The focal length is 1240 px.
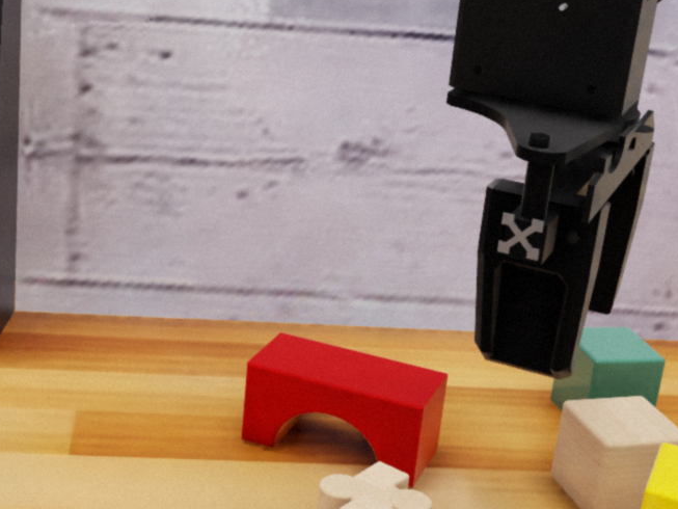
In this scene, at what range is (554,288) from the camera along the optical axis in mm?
324

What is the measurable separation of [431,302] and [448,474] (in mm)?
118

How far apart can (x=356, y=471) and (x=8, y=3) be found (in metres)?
0.202

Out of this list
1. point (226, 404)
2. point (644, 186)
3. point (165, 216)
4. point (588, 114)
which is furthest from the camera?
point (165, 216)

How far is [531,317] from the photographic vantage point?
32.9 centimetres

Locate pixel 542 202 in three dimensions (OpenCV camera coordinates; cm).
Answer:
(4.9, -1.3, 30.0)

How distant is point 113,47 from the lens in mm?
462

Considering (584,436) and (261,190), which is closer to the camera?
(584,436)

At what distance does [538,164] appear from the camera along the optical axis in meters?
0.296

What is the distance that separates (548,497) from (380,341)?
121 mm

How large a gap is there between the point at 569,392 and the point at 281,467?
0.114m

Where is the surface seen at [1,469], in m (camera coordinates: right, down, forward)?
(-0.105, 0.067, 0.382)

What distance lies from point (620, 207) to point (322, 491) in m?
0.120

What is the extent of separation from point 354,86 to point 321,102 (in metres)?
0.014

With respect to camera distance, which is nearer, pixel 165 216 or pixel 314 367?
pixel 314 367

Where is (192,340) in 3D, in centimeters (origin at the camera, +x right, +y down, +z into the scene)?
(-5.7, 3.4, 48.5)

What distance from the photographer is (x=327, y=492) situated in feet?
1.111

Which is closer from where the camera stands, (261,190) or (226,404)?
(226,404)

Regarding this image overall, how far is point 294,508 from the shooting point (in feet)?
1.242

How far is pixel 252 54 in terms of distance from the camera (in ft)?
1.538

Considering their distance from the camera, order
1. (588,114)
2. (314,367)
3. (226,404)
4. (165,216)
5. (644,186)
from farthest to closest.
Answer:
(165,216) > (226,404) > (314,367) > (644,186) > (588,114)

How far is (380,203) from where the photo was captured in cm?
49.6

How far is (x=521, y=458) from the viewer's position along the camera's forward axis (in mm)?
423
